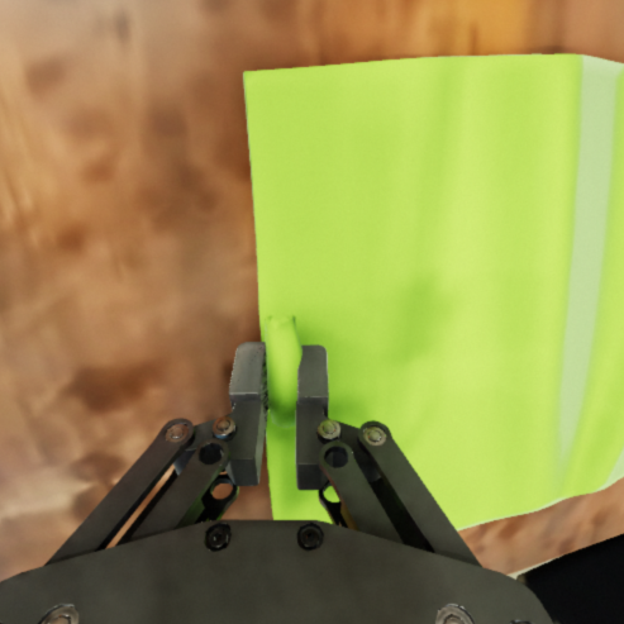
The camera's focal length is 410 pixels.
farther item, point [330, 182] vs point [556, 451]	point [556, 451]
point [290, 537] distance to camera	0.07 m
point [168, 415] depth value	0.12 m
depth reading for point [444, 263]	0.12 m
depth at point [574, 237]	0.13 m
distance from point [556, 451] to point [444, 263]	0.10 m
